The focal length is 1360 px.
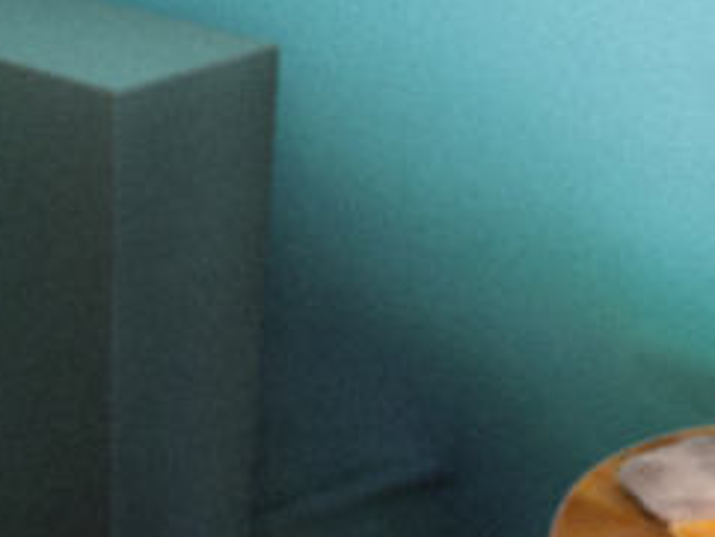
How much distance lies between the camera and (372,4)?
1750 millimetres

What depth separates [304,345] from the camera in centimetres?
198.3

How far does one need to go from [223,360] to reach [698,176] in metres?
0.73

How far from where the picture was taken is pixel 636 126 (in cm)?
159.5

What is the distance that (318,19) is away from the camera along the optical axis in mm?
1803

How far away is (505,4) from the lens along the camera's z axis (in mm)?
1645

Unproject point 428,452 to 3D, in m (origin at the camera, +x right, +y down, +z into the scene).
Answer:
(0.100, 0.260, 1.911)

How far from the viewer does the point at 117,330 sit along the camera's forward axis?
1.71 m

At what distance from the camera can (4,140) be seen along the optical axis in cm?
169.8

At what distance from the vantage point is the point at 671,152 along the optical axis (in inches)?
62.21

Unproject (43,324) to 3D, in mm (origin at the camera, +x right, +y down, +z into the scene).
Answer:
(-409, 74, 1764)

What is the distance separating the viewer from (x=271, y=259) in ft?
6.46

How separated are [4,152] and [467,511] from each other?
0.79 m

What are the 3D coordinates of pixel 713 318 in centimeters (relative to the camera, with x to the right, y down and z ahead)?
(42.1, 6.0, 161.0)
